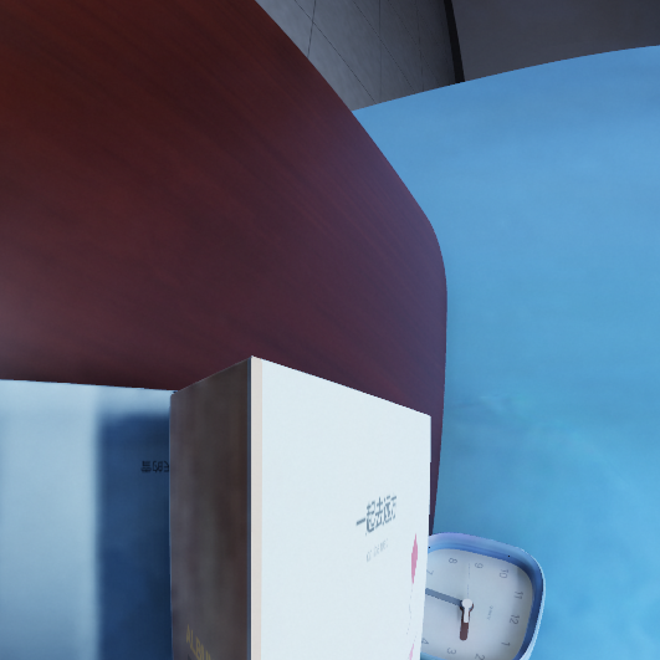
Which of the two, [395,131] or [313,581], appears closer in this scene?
[313,581]

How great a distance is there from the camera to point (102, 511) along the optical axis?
0.112 meters

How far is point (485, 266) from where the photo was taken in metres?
0.446

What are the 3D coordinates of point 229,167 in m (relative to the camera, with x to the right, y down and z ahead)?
(-0.038, -0.067, 0.209)

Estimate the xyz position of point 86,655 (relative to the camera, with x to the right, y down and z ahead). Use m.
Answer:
(-0.057, 0.076, 0.100)

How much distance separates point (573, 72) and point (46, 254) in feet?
1.799

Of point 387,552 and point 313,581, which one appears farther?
point 387,552

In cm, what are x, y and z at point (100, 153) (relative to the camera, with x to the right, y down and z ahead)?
(-6.9, -5.9, 15.3)

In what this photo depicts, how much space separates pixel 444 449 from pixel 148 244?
0.980 feet

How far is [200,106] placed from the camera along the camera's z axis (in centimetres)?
19.9

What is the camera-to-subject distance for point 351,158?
1.024 feet

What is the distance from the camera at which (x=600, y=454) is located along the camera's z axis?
33.4 cm

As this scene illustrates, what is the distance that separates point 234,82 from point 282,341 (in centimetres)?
11.8

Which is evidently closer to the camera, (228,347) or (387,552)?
(387,552)

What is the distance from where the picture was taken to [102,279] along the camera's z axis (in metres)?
0.149

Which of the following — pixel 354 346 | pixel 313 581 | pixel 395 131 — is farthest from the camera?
pixel 395 131

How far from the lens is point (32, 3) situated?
0.438 ft

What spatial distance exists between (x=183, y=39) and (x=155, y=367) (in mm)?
137

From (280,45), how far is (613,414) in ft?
1.044

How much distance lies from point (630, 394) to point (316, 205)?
0.263 meters

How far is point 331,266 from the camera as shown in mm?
272

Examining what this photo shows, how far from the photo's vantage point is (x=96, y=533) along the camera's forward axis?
110 mm

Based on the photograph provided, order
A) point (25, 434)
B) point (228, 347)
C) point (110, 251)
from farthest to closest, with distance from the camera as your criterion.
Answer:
point (228, 347)
point (110, 251)
point (25, 434)
